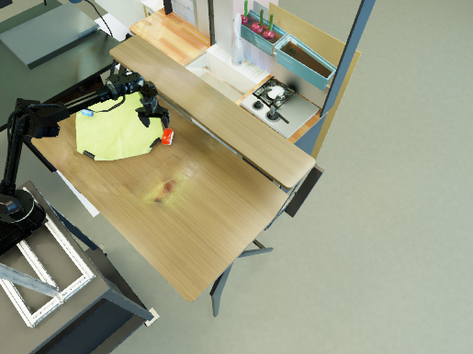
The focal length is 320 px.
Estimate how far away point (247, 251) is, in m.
1.167
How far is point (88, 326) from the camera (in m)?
1.106
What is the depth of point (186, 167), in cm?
102.3
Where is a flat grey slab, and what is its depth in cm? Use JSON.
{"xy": [53, 40], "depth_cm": 138.5}
